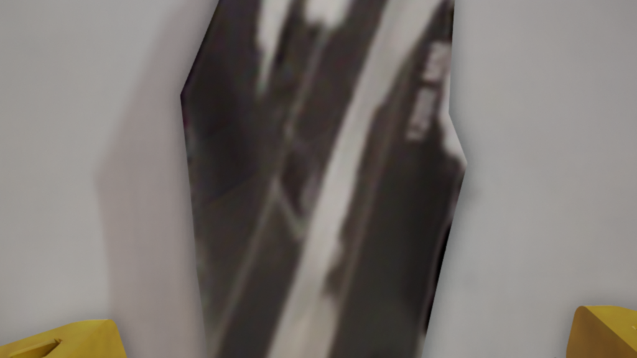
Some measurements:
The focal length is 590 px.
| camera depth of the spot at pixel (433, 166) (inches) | 4 |
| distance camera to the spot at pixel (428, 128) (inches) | 4 |
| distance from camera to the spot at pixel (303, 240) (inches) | 4 |
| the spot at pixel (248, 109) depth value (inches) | 4 |
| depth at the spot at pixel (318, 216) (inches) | 4 |
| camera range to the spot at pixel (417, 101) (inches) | 4 |
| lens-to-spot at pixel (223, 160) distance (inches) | 4 |
